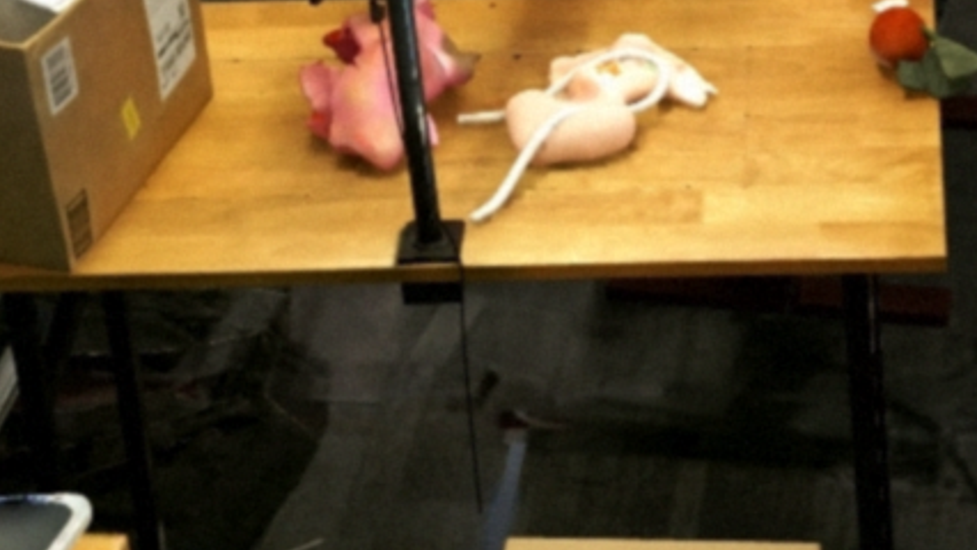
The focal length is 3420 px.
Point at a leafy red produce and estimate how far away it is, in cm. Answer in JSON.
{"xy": [900, 28], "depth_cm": 411.4}
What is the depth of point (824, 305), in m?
5.195
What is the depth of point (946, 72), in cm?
406.9
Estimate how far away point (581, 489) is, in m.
4.931
